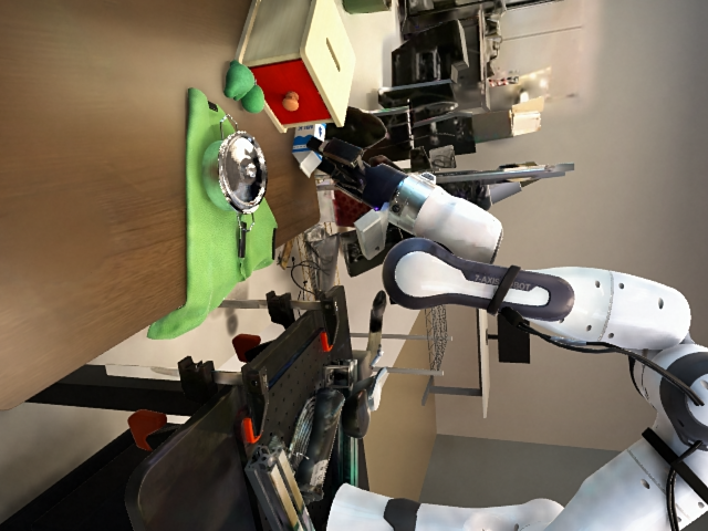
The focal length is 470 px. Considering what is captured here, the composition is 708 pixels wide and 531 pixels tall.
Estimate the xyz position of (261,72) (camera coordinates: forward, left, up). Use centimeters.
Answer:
(64.9, 12.8, 26.8)

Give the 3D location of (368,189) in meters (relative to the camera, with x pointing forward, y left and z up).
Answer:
(0.743, -0.024, 0.121)

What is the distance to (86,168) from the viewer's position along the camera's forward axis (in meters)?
0.42

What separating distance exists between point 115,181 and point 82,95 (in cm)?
7.9

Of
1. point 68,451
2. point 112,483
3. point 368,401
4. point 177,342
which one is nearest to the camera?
point 368,401

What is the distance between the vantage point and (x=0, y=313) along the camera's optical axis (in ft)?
1.16

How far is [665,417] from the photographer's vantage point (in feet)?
2.04

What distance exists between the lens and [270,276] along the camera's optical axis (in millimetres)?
2137

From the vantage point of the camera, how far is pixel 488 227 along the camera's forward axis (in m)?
0.69

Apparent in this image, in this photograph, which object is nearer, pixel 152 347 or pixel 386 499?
pixel 386 499

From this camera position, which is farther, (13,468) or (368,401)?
(13,468)

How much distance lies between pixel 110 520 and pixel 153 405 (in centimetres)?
35.6

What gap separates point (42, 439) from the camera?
112.6 cm

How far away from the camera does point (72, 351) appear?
1.332 feet

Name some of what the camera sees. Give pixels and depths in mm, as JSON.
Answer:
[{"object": "pot", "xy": [227, 205], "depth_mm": 575}, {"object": "green plush toy", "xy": [235, 86], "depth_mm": 611}]

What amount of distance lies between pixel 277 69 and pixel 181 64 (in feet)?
0.46

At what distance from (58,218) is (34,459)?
1.00 meters

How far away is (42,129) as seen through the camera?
38.5 cm
